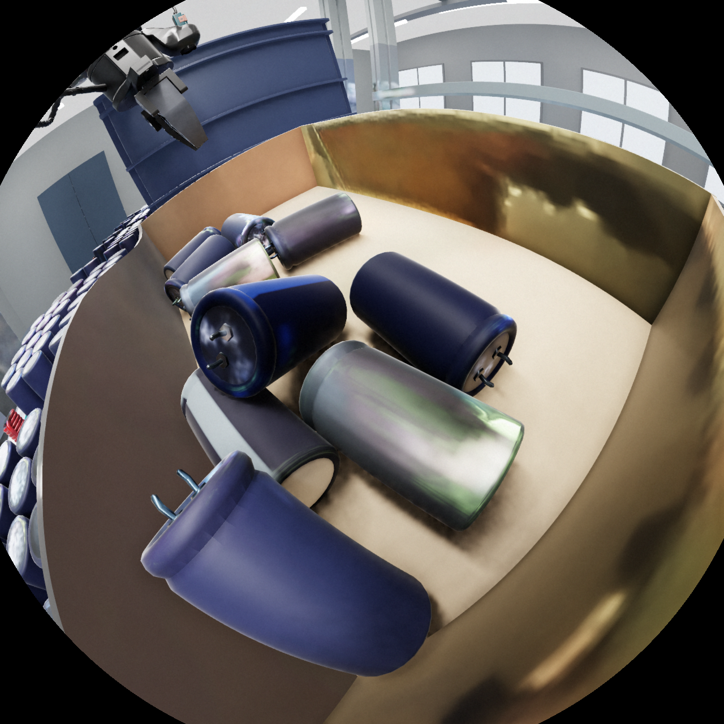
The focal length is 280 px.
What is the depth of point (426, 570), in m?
0.069
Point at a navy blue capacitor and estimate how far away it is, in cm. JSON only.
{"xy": [470, 354], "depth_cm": 7.6}
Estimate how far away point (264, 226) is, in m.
0.192
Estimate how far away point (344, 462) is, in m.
0.098
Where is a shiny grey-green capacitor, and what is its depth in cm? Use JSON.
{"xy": [395, 442], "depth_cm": 6.5}
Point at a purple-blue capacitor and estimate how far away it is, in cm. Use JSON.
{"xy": [250, 535], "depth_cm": 3.6}
